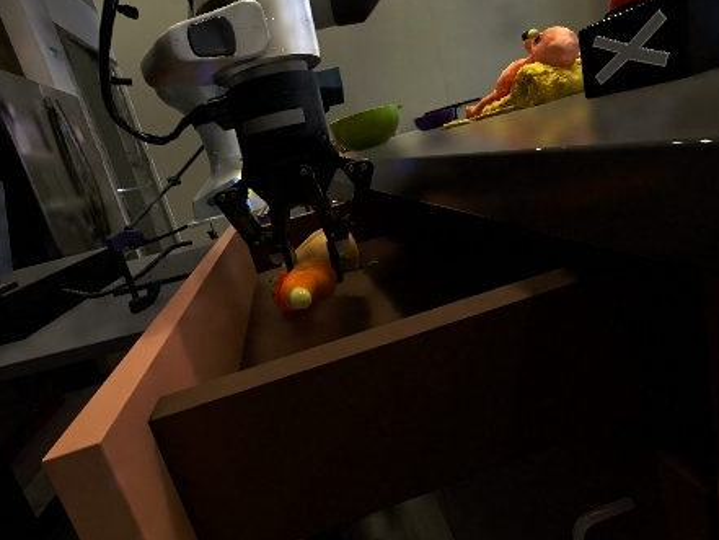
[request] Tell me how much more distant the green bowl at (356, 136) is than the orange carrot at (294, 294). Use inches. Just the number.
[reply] 26.4
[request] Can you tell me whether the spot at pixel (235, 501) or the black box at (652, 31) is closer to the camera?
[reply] spot at pixel (235, 501)
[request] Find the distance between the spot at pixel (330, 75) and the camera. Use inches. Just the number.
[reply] 12.9
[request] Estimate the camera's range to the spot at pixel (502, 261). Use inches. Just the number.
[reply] 15.3
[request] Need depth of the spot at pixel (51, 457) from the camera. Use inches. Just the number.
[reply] 4.5
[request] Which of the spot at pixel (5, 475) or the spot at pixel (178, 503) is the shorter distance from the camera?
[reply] spot at pixel (178, 503)
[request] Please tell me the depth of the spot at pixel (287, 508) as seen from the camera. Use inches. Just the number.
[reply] 6.8
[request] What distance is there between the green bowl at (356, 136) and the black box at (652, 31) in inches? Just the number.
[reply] 24.3
